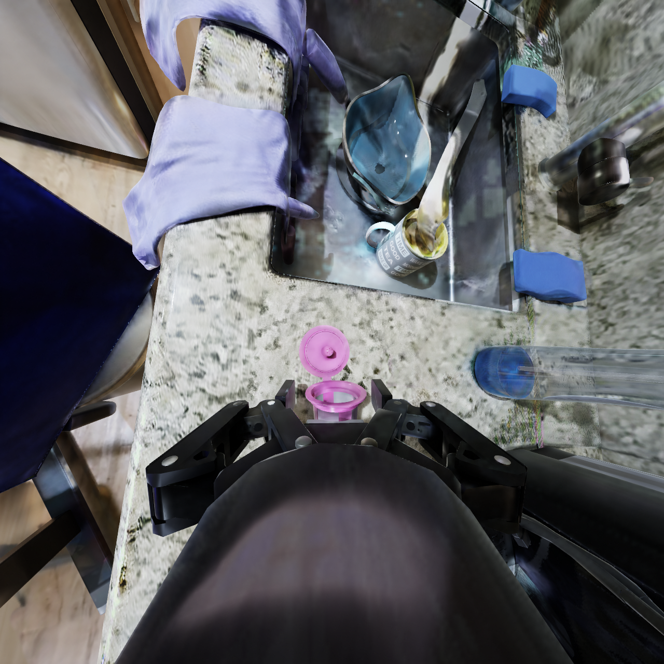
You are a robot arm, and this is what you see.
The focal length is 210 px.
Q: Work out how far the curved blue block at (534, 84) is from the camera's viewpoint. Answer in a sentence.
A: The camera is 0.348 m from the curved blue block at (534, 84).
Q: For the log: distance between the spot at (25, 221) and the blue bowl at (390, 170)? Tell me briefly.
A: Looks like 0.509 m.
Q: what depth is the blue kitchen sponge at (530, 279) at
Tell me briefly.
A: Close to 0.296 m.
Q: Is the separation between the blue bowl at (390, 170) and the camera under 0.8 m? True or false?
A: true
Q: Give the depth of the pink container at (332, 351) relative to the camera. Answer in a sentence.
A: The pink container at (332, 351) sits about 0.193 m away.
